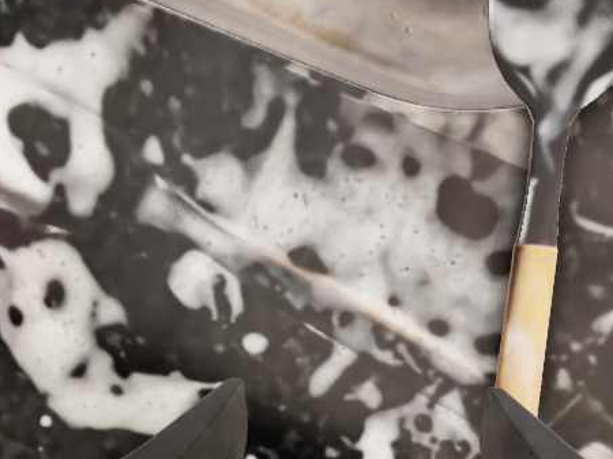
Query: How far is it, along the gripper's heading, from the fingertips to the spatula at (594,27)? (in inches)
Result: The spatula at (594,27) is 5.6 in ahead.
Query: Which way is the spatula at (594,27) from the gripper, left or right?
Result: Going by the photo, right.
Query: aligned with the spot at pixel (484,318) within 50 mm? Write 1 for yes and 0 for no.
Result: 0
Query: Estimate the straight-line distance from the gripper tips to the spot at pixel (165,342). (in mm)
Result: The fingertips are 207 mm from the spot at pixel (165,342).
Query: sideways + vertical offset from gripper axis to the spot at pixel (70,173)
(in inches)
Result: To line the gripper up with the spot at pixel (70,173) in its own frame, it should move 5.8 in left and 0.5 in down.
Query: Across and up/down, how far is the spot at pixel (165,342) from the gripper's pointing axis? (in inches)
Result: In gripper coordinates, pointing the fingers straight at the spot at pixel (165,342) calls for a shift of 4.1 in left and 3.8 in down.
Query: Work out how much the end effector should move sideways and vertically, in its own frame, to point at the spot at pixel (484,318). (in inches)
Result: The alignment correction needed for the spot at pixel (484,318) in the gripper frame is 2.1 in right and 2.6 in down.
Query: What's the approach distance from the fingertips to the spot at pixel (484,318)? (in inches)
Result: 5.3 in.
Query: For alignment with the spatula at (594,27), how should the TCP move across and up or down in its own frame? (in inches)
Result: To center the spatula at (594,27) on the tool axis, the gripper moves 3.3 in right and 2.3 in up.
